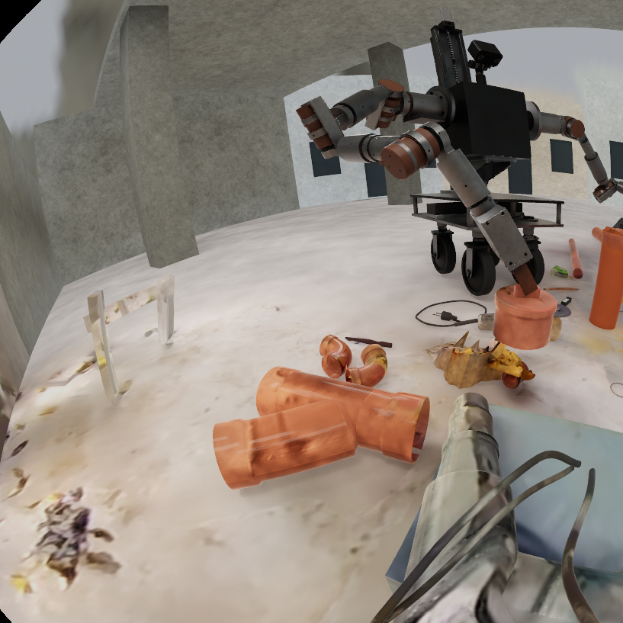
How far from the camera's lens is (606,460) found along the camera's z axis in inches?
8.96

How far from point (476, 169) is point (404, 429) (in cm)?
101.4

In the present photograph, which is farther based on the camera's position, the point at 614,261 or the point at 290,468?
the point at 614,261

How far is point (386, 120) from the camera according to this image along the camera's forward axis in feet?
2.706

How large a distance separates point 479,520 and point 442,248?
4.086 feet

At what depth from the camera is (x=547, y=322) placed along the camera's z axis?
39.1cm

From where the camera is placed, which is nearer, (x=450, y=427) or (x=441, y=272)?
(x=450, y=427)

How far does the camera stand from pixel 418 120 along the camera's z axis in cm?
83.1

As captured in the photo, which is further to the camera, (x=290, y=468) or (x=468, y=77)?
(x=468, y=77)

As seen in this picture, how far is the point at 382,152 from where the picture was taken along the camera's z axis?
1.288 feet

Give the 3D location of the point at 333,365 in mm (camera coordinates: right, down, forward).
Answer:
(56, 140, 774)

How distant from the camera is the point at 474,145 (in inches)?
32.51

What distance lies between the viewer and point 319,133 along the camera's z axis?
0.591 meters

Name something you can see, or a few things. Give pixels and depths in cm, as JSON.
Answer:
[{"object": "orange pipe end cap", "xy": [532, 332], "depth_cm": 39.8}, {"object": "orange pipe segment", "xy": [608, 280], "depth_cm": 61.0}, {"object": "orange wye fitting", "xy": [318, 412], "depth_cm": 47.2}]

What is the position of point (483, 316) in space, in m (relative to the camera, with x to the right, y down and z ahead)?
(0.504, 0.012, 0.796)

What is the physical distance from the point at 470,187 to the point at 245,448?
0.523 meters

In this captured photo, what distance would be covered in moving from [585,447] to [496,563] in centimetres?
26.8

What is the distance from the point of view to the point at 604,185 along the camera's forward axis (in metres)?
0.836
